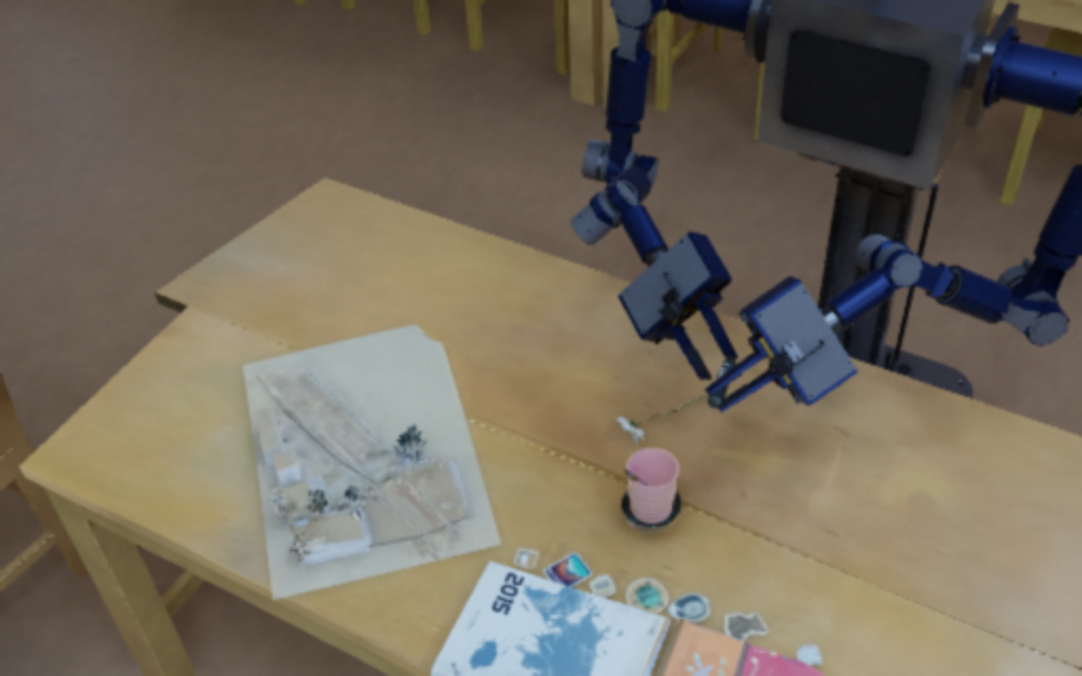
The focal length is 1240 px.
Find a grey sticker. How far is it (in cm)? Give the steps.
Position in the image: (738, 624)
Edges: (725, 627), (767, 627)
Span in the image = 767 - 725 = 42 px
Physical span ~ 6.0 cm
Distance = focal length * physical span / span in the image = 1240 * 6.0 / 42 = 177.1 cm
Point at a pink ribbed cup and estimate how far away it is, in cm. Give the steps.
Position in the image: (649, 461)
Edges: (651, 447), (651, 523)
Span in the image = 523 - 447 = 76 px
Physical span ~ 11.6 cm
Distance = focal length * physical span / span in the image = 1240 * 11.6 / 76 = 189.3 cm
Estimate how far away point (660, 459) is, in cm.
188.1
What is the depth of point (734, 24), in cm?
191.1
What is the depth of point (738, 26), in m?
1.911
